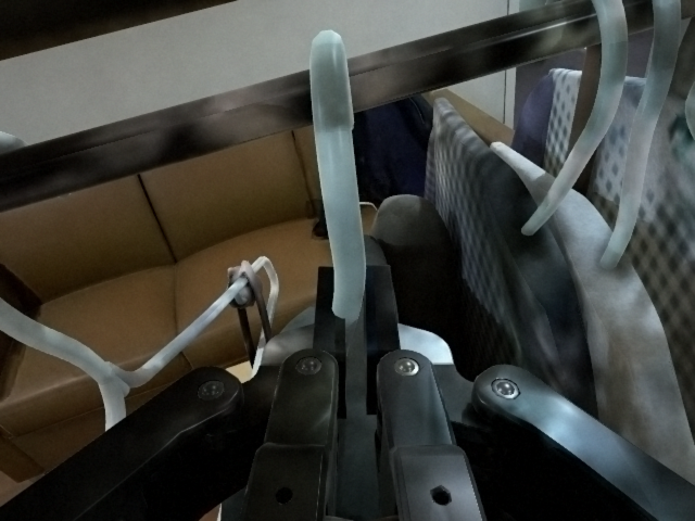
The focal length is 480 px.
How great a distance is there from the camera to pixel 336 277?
0.107 m

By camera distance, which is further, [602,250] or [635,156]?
[602,250]

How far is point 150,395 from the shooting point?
1.564 metres

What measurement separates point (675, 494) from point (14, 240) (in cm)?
206.0

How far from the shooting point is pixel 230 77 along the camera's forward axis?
184.6 cm

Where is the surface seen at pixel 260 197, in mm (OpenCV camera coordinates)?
(-343, -249, 1879)

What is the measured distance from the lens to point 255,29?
177.7 cm

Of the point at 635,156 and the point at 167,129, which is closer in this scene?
the point at 167,129

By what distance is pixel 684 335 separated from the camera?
258mm

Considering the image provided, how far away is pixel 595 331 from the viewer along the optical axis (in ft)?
0.686

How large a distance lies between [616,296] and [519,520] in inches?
5.77

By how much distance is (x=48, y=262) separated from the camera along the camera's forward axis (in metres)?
1.767

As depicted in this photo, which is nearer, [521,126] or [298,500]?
[298,500]

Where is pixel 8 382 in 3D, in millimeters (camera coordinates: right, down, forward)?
(-1054, 380, 1488)

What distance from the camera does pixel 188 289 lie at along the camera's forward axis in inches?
67.05

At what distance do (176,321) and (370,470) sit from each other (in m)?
1.579

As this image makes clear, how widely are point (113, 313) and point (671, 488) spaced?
1.806 metres
